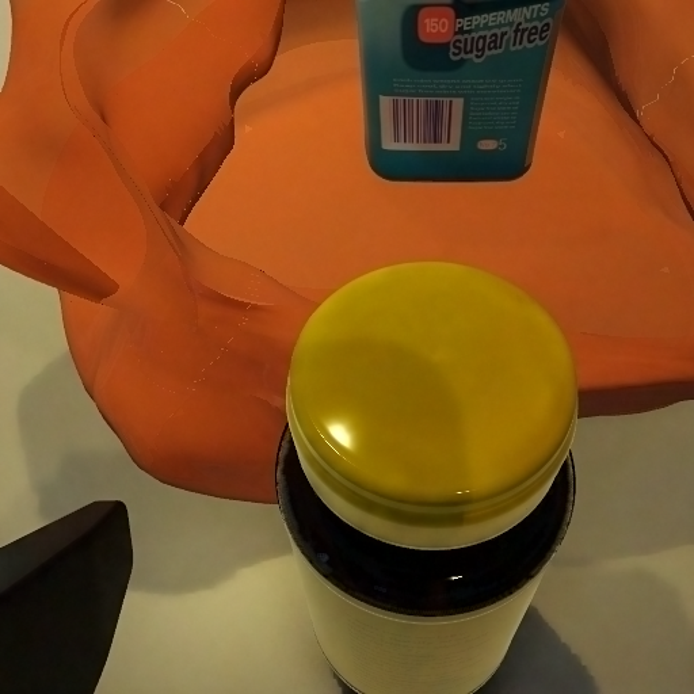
State the distance between the gripper fingertips and the spot at (x=19, y=309). Reply in plain English. Straight-line range from the fingertips to the spot at (x=19, y=309): 19.1 cm.
How far ahead of the fingertips, along the approach axis, is the spot at (x=19, y=373)? Reply in plain English. Measured along the approach axis, the fingertips are short of the spot at (x=19, y=373) by 12.8 cm.
Using the camera on the wrist, should the hand be nudged up or down to point right at the spot at (x=494, y=575)? Reply in plain English. Judging by the wrist camera, the tool tip reaches alignment with the spot at (x=494, y=575) by moving down.
The spot at (x=19, y=373), left of the hand or right of it? Reply in plain English. With respect to the fingers, the spot at (x=19, y=373) is located on the left.
how far forward must the claw go to be level with the spot at (x=494, y=575)
Reply in plain English. To be level with the spot at (x=494, y=575), the gripper must still advance 0.6 cm.
